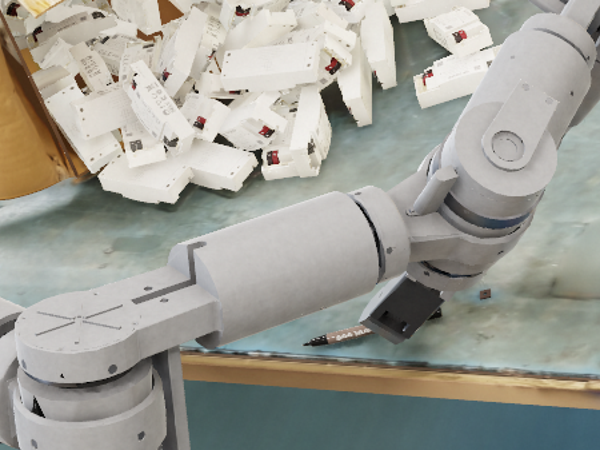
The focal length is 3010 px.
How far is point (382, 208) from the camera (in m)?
2.028
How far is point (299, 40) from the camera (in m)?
2.902
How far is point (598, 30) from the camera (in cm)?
229.5
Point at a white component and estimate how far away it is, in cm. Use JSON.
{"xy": [40, 43], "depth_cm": 304.4}
